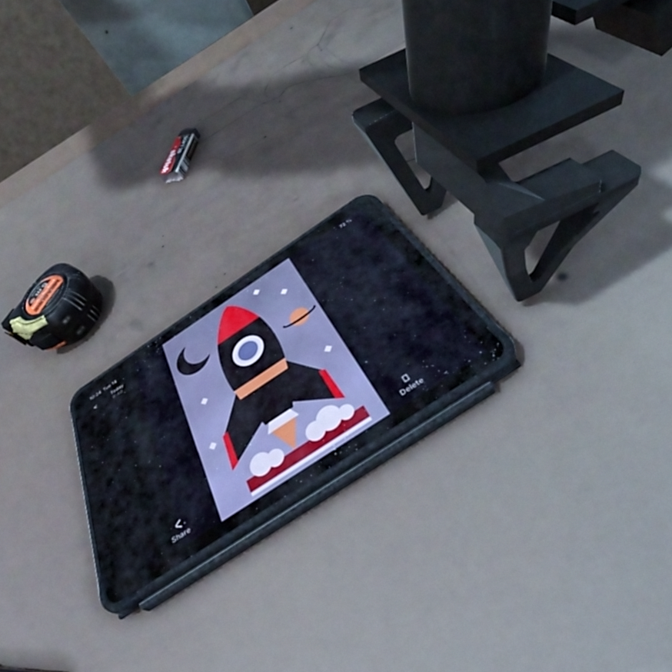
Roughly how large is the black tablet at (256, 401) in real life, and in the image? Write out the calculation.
Real span ≈ 25.7 cm
Endpoints: (86, 509), (452, 278)
Span in pixels = √((452 - 86)² + (509 - 278)²) = 433 px
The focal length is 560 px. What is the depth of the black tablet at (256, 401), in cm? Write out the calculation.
Depth = focal length × real span / span in pixels = 560 × 25.7 / 433 = 33.2 cm
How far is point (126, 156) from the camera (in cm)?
57.9
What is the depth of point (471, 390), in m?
0.278
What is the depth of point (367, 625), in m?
0.254
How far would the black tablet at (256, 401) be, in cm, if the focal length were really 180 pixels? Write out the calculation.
Depth = focal length × real span / span in pixels = 180 × 25.7 / 433 = 10.7 cm
